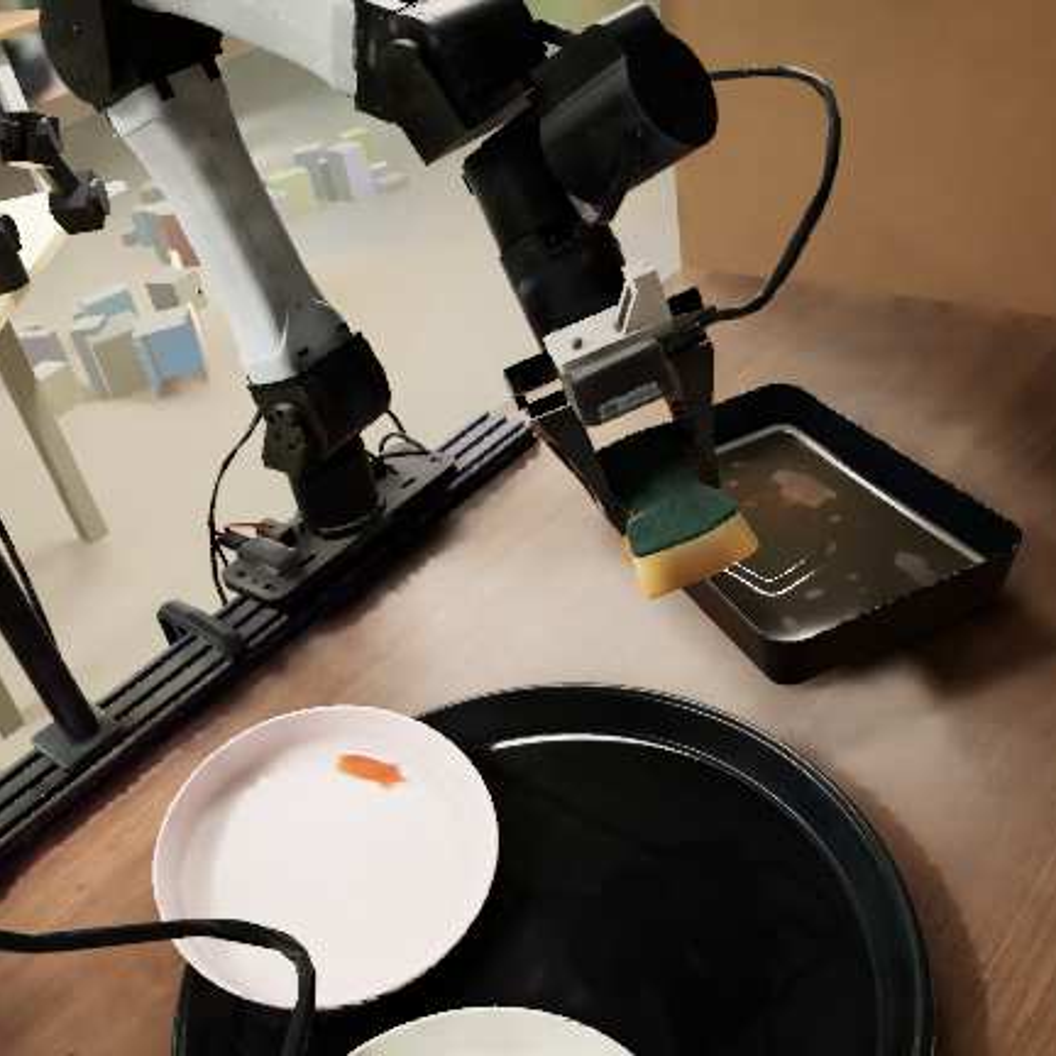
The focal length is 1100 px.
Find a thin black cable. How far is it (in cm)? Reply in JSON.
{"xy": [35, 602], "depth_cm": 70.0}
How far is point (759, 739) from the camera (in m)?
0.611
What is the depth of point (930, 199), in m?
0.986
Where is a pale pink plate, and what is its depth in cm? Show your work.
Position in the image: (309, 795)
Opposite edges: (198, 767), (471, 924)
Size in the image = √((471 - 198)² + (924 - 767)²) = 315 px
Actual size ≈ 18.1 cm
Depth = focal length · actual size / size in the image = 1100 · 18.1 / 315 = 63.2 cm
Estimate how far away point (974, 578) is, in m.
0.666
